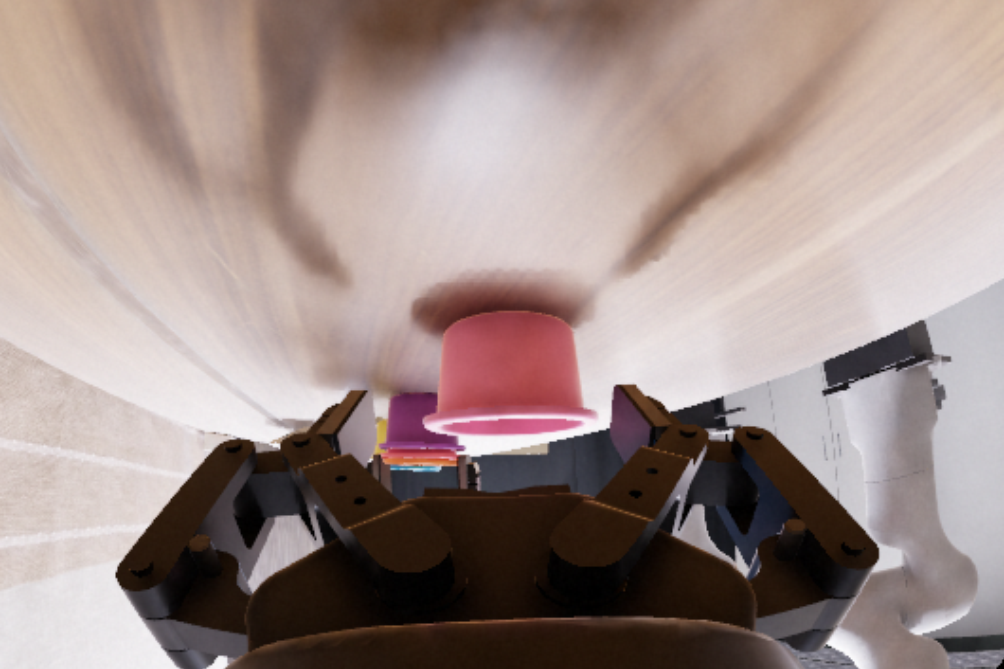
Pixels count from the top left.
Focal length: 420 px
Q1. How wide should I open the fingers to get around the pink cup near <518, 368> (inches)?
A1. 2.2

